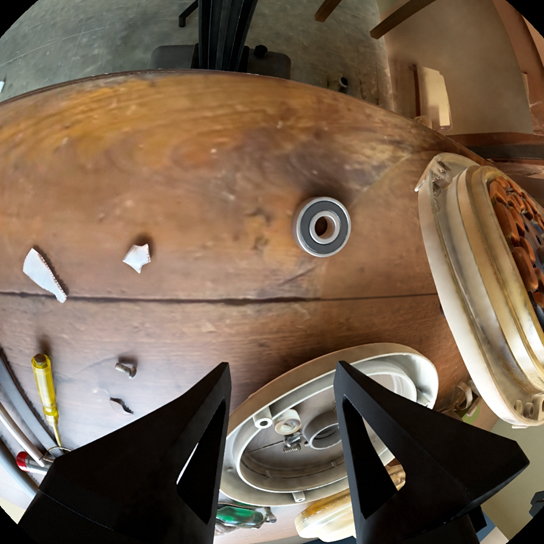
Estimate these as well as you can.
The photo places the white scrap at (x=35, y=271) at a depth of 9.7 cm.
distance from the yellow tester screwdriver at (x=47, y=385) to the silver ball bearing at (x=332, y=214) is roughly 21.7 cm
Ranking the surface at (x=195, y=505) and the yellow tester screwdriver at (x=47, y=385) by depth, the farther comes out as the yellow tester screwdriver at (x=47, y=385).
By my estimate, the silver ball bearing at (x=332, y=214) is 12.4 cm from the camera.
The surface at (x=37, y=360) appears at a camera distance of 10.1 cm.
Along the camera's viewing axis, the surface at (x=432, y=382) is 16.2 cm out.
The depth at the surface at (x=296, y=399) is 13.0 cm.
